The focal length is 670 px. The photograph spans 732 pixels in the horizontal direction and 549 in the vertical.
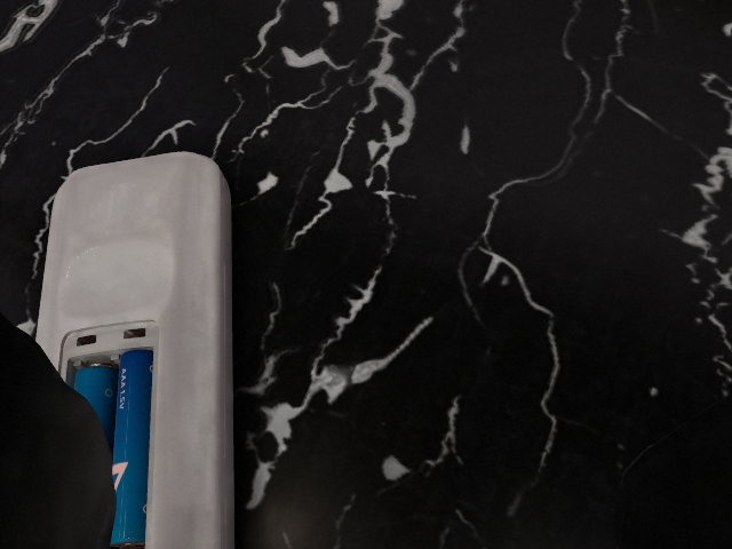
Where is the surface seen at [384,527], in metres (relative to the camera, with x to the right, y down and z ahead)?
(0.004, 0.058, 0.154)

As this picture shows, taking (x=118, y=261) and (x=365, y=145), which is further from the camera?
(x=365, y=145)

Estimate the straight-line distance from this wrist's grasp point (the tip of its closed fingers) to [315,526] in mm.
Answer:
72

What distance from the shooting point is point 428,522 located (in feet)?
0.501

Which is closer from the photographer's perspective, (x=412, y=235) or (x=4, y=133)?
(x=412, y=235)

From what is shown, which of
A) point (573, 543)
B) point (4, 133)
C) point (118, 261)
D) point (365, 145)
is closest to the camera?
point (573, 543)

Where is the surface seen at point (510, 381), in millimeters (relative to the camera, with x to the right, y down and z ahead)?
(35, 26, 164)

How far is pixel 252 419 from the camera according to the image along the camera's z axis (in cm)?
16.9

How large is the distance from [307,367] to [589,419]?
7.0 cm

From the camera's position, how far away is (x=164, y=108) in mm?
217

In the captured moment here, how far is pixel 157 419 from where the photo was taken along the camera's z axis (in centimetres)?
14.9

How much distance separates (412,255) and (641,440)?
0.072 metres

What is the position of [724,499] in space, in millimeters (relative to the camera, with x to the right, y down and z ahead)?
(36, 23, 67)

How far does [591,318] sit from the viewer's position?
167 mm

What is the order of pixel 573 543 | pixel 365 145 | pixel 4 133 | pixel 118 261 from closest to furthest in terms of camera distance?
pixel 573 543
pixel 118 261
pixel 365 145
pixel 4 133

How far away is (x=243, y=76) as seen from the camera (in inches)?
8.57

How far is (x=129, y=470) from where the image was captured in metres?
0.146

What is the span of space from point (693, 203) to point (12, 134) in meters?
0.210

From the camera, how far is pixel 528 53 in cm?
20.5

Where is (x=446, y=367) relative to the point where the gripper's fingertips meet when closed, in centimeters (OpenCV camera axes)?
(1.9, 0.0, 7.3)

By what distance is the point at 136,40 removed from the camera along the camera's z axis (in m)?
0.231

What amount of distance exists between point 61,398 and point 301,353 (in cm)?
10.9

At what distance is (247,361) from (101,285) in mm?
41

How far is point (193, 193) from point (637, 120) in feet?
0.412

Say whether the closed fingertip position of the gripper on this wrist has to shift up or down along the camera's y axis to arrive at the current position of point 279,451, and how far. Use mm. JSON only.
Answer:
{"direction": "down", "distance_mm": 20}

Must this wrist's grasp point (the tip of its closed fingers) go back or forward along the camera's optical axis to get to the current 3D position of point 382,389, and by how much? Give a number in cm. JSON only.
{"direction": "forward", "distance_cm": 7.2}

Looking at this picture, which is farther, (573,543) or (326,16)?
(326,16)
